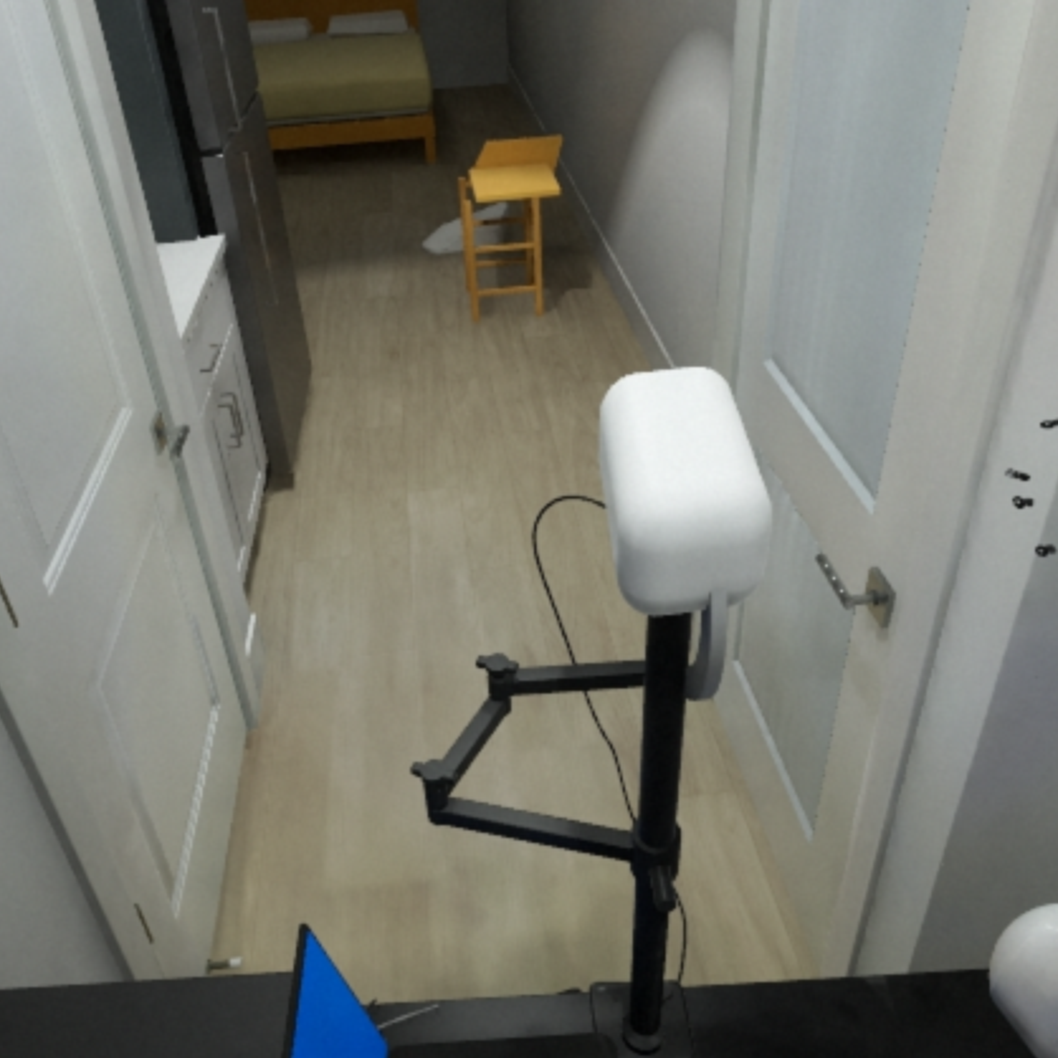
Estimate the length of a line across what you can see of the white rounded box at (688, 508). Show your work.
Actual span ~ 22.8 cm
Opposite edges: (667, 370), (716, 690)
Apparent span = sqrt((716 - 667)**2 + (690 - 370)**2) = 324 px
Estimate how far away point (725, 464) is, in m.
0.638
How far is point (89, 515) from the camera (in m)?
1.586
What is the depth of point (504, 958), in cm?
200.0
